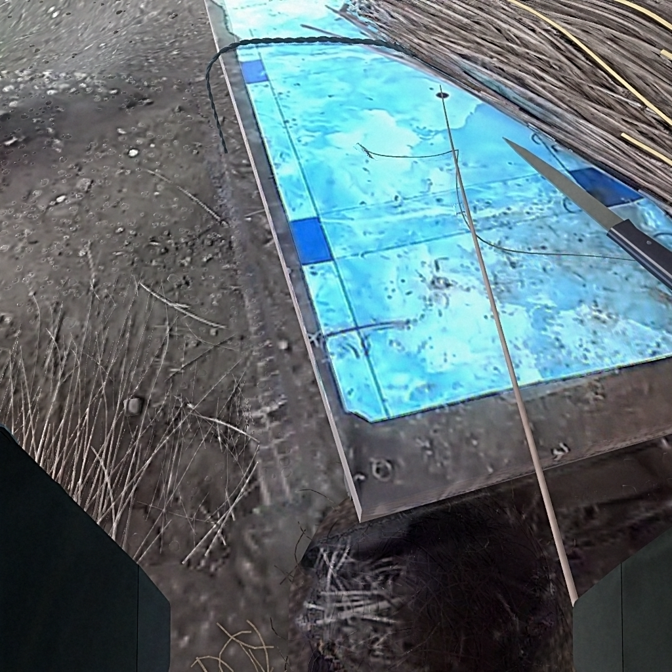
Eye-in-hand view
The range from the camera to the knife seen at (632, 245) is 334 mm.
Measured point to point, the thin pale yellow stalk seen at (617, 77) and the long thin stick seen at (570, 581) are 428 mm apart.
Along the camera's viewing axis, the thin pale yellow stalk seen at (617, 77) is 421 mm out.
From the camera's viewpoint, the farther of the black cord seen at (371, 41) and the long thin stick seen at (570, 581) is the black cord.
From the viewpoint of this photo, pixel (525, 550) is 619 mm away.
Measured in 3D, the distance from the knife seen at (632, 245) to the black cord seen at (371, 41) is 376 mm.
